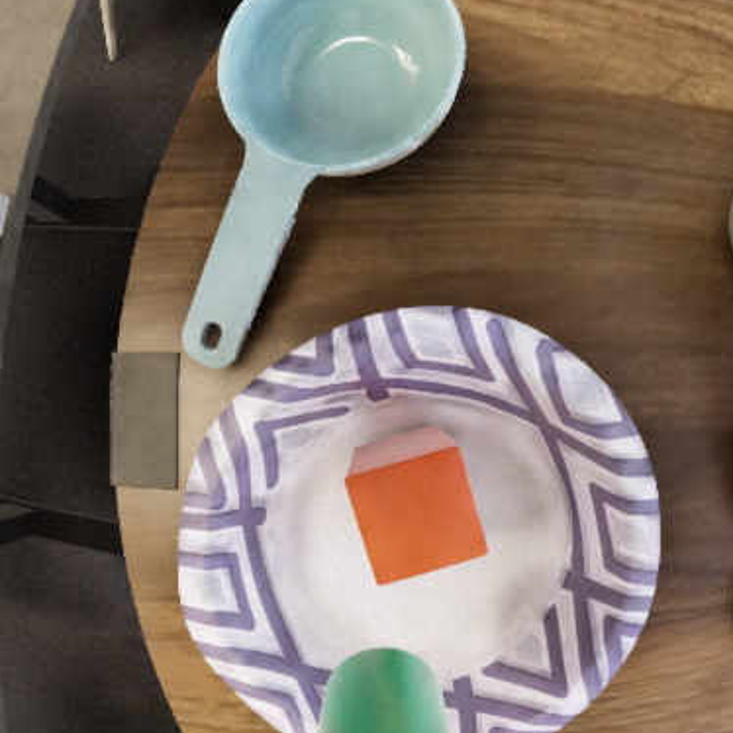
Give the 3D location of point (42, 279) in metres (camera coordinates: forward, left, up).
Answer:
(1.337, 0.813, 0.217)

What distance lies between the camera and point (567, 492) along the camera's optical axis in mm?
191

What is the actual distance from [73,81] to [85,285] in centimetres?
59.4

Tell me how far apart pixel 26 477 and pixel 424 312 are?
145.7 cm

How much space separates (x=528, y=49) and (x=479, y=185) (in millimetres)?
67

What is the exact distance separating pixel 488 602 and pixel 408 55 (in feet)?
0.668

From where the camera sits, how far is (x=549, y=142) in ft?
0.695

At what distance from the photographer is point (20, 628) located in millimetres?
1283

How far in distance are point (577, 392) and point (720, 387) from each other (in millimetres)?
83

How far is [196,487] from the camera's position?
0.560 ft

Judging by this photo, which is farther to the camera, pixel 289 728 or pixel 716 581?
pixel 716 581

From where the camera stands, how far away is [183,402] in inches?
8.29

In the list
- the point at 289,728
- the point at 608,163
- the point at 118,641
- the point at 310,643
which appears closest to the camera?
the point at 289,728

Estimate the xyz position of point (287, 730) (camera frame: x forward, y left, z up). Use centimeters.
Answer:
(16.6, 2.6, -11.6)

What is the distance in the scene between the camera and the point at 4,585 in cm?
129.2

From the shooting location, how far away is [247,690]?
166mm

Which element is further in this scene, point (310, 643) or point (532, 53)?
point (532, 53)

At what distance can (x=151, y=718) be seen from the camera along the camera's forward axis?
4.119 feet

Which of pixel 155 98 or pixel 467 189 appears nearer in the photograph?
pixel 467 189

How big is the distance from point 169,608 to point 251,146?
6.65 inches

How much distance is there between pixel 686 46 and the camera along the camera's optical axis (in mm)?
213

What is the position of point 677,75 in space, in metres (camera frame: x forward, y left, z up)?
(0.212, -0.133, 0.126)

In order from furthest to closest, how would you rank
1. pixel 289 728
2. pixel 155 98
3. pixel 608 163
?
pixel 155 98 > pixel 608 163 > pixel 289 728
